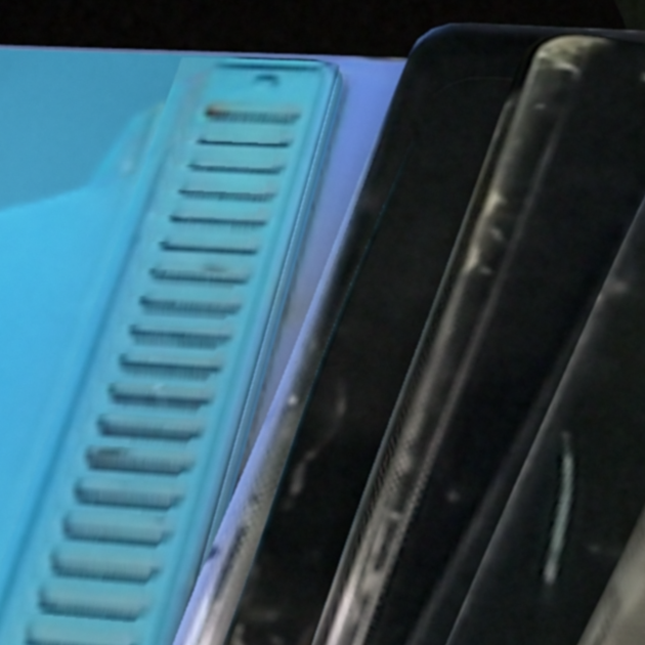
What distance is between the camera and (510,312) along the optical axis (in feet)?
0.970

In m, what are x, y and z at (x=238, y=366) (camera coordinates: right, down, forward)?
(-0.013, 0.007, 0.316)

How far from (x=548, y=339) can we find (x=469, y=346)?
0.011 m

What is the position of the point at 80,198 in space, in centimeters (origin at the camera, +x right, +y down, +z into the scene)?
(-4.1, -2.1, 34.9)

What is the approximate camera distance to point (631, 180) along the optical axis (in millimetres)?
313

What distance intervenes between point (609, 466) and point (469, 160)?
7.4 cm

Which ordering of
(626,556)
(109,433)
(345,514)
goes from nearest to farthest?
(626,556)
(345,514)
(109,433)

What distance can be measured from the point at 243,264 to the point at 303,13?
559 millimetres

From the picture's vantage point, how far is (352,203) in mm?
333

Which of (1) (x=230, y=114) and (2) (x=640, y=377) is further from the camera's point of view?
(1) (x=230, y=114)

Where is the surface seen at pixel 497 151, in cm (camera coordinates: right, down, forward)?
(2.7, -2.6, 32.0)

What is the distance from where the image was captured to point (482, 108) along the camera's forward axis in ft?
1.106

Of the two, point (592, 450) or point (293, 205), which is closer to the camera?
point (592, 450)

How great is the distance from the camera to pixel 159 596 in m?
0.287

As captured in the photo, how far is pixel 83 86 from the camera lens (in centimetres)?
37.0

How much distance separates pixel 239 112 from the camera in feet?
1.176

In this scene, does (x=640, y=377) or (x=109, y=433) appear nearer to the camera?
(x=640, y=377)

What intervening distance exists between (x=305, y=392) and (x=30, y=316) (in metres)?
0.052

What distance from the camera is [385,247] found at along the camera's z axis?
317 millimetres

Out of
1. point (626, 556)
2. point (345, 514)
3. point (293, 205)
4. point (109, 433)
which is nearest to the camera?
point (626, 556)

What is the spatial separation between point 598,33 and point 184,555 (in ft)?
0.408

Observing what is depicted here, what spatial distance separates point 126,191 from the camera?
13.74 inches

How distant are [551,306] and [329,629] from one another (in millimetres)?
63
